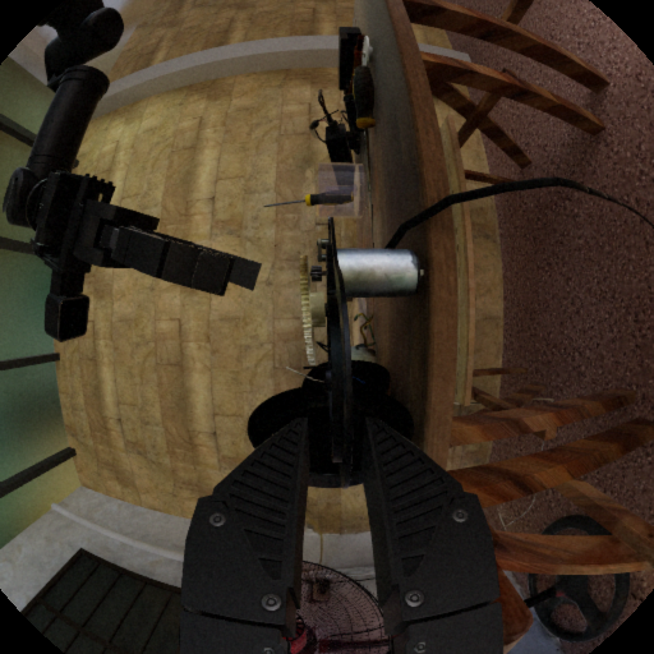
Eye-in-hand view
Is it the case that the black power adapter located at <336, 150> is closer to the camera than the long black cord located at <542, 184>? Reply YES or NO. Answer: NO
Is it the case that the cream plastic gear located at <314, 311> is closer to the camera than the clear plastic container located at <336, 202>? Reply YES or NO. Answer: YES
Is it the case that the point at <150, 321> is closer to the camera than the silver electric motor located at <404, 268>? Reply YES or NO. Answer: NO
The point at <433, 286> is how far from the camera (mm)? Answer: 183
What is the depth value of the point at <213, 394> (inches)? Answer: 47.8
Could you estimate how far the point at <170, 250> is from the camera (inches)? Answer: 6.3
